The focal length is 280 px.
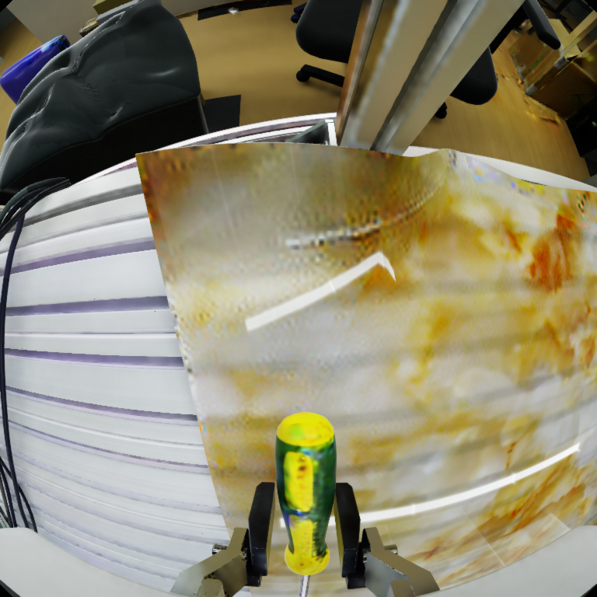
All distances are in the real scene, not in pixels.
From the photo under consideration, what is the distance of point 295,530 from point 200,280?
137 millimetres

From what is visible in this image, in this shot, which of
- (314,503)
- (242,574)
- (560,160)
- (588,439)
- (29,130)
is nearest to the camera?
(242,574)

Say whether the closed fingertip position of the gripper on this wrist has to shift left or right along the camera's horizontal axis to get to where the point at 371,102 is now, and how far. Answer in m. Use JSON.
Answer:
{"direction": "right", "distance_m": 0.021}

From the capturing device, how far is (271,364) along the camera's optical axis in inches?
6.38

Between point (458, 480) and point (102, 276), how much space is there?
30.7 centimetres

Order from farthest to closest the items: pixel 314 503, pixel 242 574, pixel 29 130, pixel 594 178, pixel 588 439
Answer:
pixel 594 178
pixel 29 130
pixel 588 439
pixel 314 503
pixel 242 574

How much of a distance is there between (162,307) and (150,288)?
1.7cm

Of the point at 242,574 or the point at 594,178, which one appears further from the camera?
the point at 594,178

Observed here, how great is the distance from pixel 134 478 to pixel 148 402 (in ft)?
0.25

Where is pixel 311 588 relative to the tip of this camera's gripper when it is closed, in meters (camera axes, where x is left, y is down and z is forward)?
(-0.008, 0.165, 0.041)

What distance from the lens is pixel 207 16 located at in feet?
3.00

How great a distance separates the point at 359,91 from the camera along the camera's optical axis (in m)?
0.08

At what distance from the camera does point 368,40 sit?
2.68 inches

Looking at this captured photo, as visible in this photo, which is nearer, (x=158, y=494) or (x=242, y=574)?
(x=242, y=574)

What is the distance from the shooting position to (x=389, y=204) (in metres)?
0.13

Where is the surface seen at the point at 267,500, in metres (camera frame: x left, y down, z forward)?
(0.014, 0.092, 0.106)

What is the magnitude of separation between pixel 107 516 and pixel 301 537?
223 mm

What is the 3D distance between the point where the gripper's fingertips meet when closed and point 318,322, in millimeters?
97

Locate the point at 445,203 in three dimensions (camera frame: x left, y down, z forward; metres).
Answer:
(-0.095, -0.062, 0.161)

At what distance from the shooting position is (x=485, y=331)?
16.6 centimetres

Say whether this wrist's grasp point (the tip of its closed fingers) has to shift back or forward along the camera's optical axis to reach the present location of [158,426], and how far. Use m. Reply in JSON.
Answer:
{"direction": "forward", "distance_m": 0.045}

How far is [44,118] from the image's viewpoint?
298 millimetres

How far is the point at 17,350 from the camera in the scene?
179mm

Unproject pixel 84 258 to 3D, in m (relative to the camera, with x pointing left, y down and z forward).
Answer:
(0.169, -0.032, 0.179)

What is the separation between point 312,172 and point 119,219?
14.6 centimetres

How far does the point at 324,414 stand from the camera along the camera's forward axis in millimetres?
166

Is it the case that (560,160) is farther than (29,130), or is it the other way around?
(560,160)
